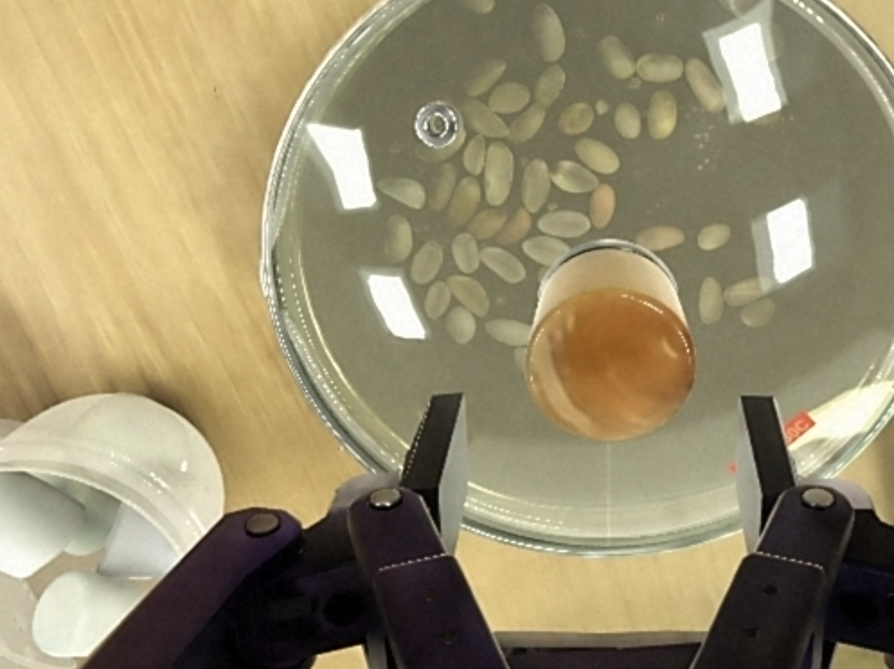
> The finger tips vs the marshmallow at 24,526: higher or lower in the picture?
Higher
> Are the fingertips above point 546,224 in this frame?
No
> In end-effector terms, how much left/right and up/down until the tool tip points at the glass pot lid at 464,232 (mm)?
left by 32, up by 26
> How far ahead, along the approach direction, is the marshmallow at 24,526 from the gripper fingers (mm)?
85
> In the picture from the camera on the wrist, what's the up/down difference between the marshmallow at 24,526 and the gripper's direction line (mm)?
down by 80
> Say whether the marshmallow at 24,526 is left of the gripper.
Yes
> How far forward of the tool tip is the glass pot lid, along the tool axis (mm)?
46
